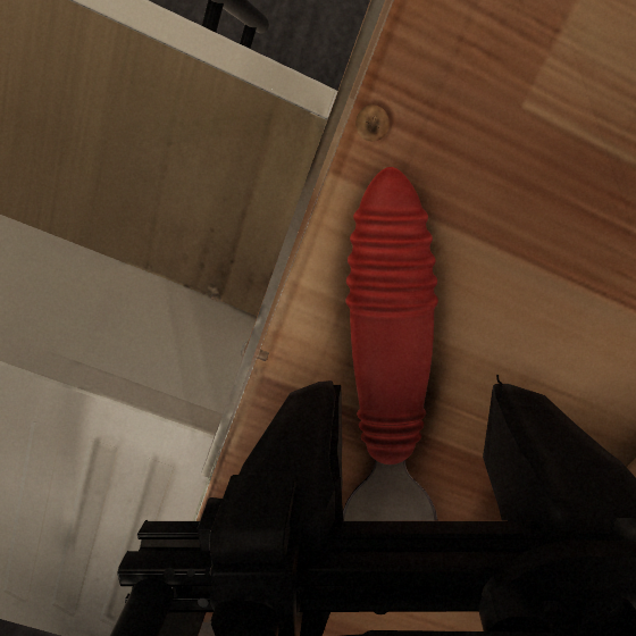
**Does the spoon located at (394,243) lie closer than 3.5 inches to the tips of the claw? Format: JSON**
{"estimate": true}

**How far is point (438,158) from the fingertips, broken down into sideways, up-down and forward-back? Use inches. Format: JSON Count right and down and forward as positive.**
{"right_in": 0.2, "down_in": -2.3, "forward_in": 0.9}

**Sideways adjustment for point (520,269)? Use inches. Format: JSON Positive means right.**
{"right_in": 1.1}

